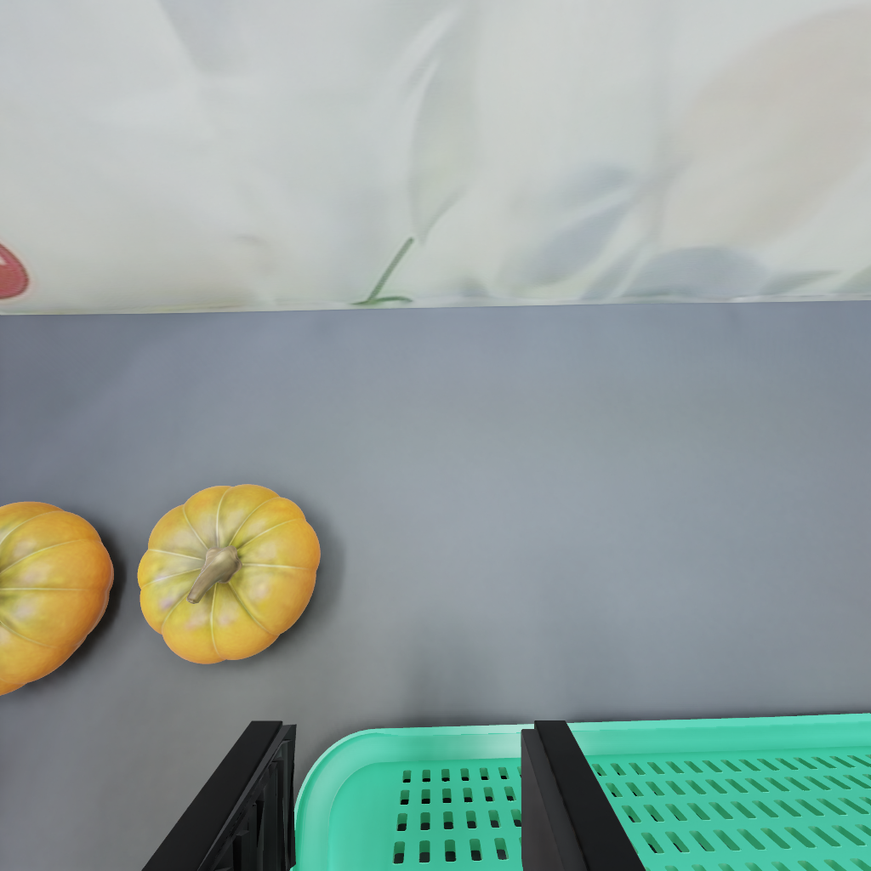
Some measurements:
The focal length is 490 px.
### What is the projected distance from the fingertips to the orange pumpkin near 210,598 along the approach direction? Reply in plain English.
Estimated 102 mm.

### I'm aiming for the orange pumpkin near 210,598: left or right from here? Reply in plain English.
It's left for the orange pumpkin near 210,598.

### Horizontal and vertical move so the jaws point at the surface at 704,419? Reply in plain English.
165 mm right and 88 mm up, roughly.

### What lateral correction lines the TCP up with the surface at 660,765? Reply in plain English.
Roughly 101 mm right for the surface at 660,765.

### How far off are the gripper fingertips from the surface at 14,414? Reply in plain English.
About 310 mm.

### What distance along the pointing axis separates the jaws from the surface at 704,419? Reply in plain English.
Roughly 187 mm ahead of the tips.

### on the wrist cam picture how far up or down is the orange pumpkin near 210,598 from where the fingers aim
Reply in plain English.
I'd say 9 mm up.

### depth from camera for the surface at 660,765
Reply in plain English.
208 mm from the camera.

